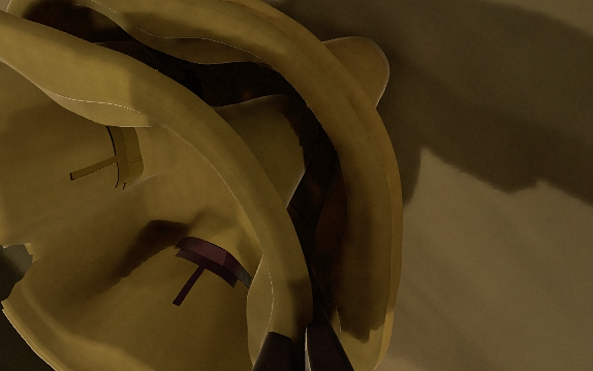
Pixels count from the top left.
Which of the spot at (192,177) and the spot at (74,82) is at the front, depth-wise?
the spot at (74,82)
Which is nearer in depth, the spot at (272,246) or the spot at (100,142)?
the spot at (272,246)
How far does the spot at (98,84) lie from the point of view of this shot, in inches? A rough figure will do.
roughly 5 inches
Estimate the distance that separates the spot at (129,98) and the spot at (192,177). Give it in inches. A rough figure will do.
roughly 3 inches
distance camera the spot at (129,98)
Give it in inches. A rough figure will do.
roughly 5 inches
Tell me how far into the scene the spot at (305,56) sits, measured from the camera. Give it in inches. A rough figure will do.
roughly 5 inches
Please give distance of the spot at (100,142) from the spot at (305,56). Give it in inches. A rough figure will do.
roughly 3 inches
